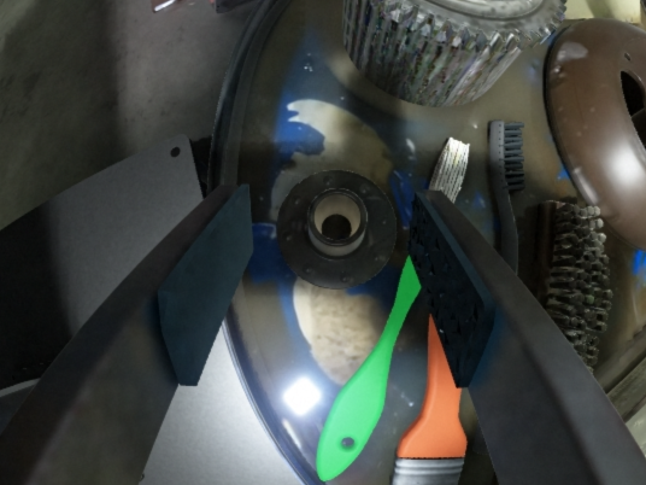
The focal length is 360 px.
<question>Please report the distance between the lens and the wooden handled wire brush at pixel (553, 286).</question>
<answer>14.4 centimetres</answer>
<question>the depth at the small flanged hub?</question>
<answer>12.6 centimetres</answer>
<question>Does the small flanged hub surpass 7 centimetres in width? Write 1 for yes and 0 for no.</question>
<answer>0</answer>
